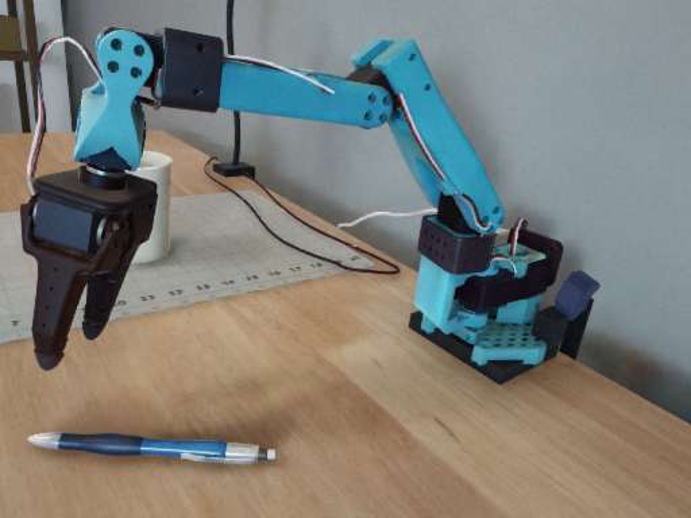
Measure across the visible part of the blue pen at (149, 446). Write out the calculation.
Real span ~ 13.9 cm
Edges: (28, 438), (276, 455)
Apparent span = sqrt((276 - 28)**2 + (455 - 438)**2) = 249 px
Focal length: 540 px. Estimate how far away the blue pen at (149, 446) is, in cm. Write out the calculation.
Depth = focal length * real span / apparent span = 540 * 13.9 / 249 = 30.1 cm
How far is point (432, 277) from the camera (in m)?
0.411
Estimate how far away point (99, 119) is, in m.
0.254
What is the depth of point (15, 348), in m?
0.396
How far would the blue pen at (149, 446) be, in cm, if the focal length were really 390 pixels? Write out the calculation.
Depth = focal length * real span / apparent span = 390 * 13.9 / 249 = 21.8 cm
